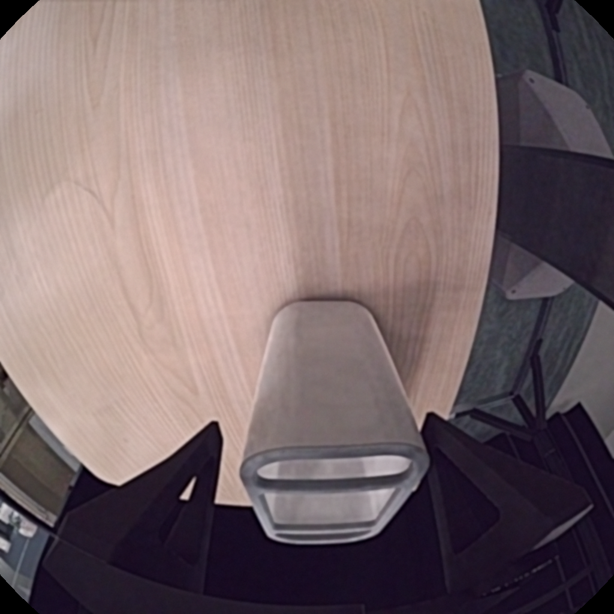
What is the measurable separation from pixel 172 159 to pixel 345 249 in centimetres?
12.0

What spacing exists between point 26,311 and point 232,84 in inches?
11.50

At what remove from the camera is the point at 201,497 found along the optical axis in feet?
0.282

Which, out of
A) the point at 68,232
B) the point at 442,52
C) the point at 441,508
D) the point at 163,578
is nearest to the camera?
the point at 163,578

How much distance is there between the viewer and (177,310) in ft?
0.619

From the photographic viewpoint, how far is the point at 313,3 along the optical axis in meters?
0.090

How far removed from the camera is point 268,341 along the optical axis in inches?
6.29

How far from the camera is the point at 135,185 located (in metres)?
0.143

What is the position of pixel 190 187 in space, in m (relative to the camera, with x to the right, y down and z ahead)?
(-0.069, -0.071, 0.147)

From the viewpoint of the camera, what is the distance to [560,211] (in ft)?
0.590

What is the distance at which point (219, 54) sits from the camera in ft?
0.348

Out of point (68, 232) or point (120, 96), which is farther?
point (68, 232)

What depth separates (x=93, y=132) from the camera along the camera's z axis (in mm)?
121

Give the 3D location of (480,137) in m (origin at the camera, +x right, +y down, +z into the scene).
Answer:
(0.107, -0.105, 0.128)

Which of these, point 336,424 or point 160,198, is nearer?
point 336,424

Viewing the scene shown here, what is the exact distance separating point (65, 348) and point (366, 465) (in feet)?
1.008

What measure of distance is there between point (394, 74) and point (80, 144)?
0.203 m

